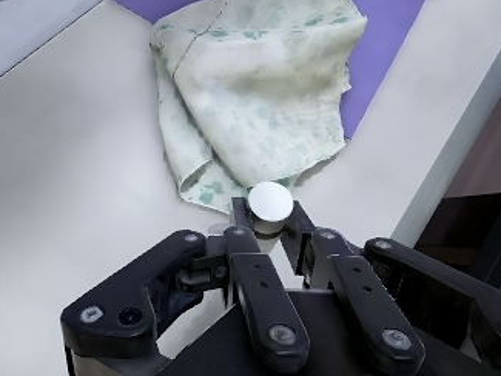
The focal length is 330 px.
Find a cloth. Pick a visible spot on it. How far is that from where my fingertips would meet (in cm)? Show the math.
Where the fingertips would meet: pixel (263, 216), depth: about 17.3 cm
Cloth: pixel (236, 97), depth: about 29.4 cm
Ahead = object depth - fingertip depth = 29.4 - 17.3 = 12.1 cm
Right of the fingertips: about -0.1 cm
Down from the fingertips: about -10.2 cm
Total distance = sqrt(ahead^2 + right^2 + down^2) = sqrt(12.1^2 + (-0.1)^2 + (-10.2)^2) = 15.8 cm
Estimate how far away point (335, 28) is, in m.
0.271
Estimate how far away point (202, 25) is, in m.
0.294
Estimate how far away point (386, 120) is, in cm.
33.3
